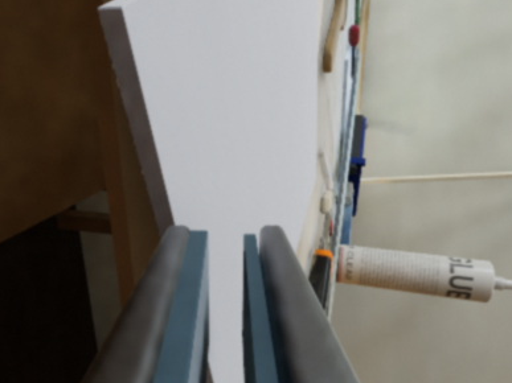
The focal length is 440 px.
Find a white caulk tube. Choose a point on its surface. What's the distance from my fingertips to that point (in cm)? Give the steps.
Where the fingertips would meet: pixel (225, 285), depth ~ 7.8 cm
White caulk tube: pixel (397, 274), depth ~ 60.6 cm
Forward = object depth - fingertip depth = 60.6 - 7.8 = 52.8 cm
Right of the fingertips ~ 23.0 cm
Down from the fingertips ~ 6.9 cm
Total distance = sqrt(forward**2 + right**2 + down**2) = sqrt(52.8**2 + 23.0**2 + 6.9**2) = 58.0 cm
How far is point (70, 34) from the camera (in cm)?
104.1
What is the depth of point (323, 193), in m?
0.458
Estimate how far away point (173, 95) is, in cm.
8.6
